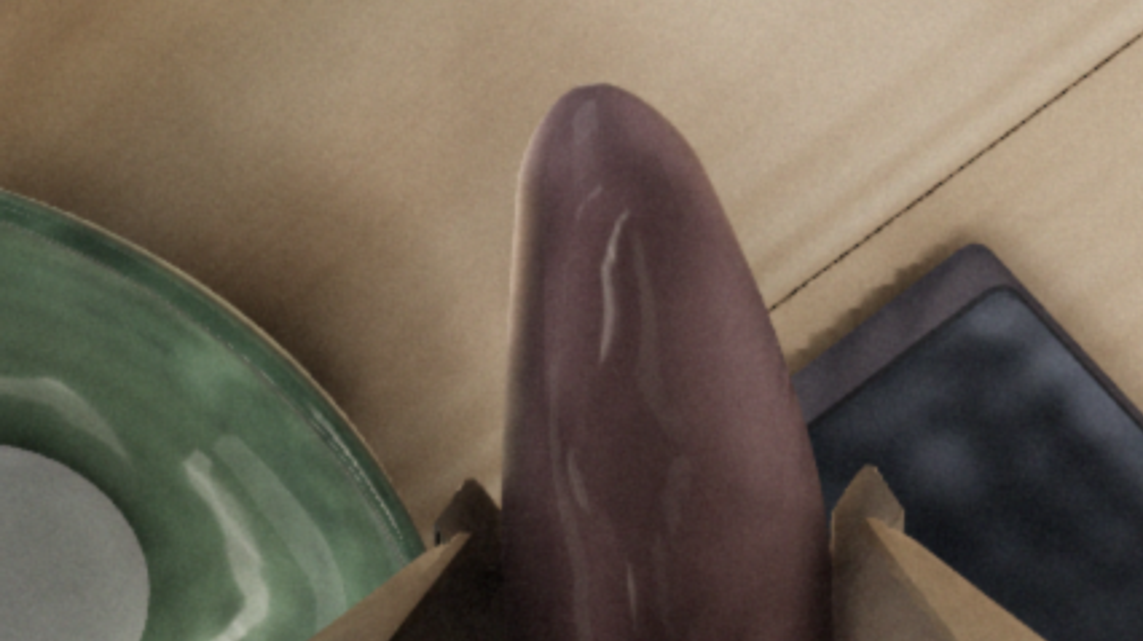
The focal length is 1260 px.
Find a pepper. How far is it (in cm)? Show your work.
Location: (696, 521)
Edges: (505, 376), (791, 376)
Apparent size = 791 - 505 = 286 px
Real size ~ 3.2 cm
Depth = focal length * real size / apparent size = 1260 * 3.2 / 286 = 14.1 cm
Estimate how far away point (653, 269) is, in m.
0.13
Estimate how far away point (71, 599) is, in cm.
22.4
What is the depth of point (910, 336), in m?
0.23
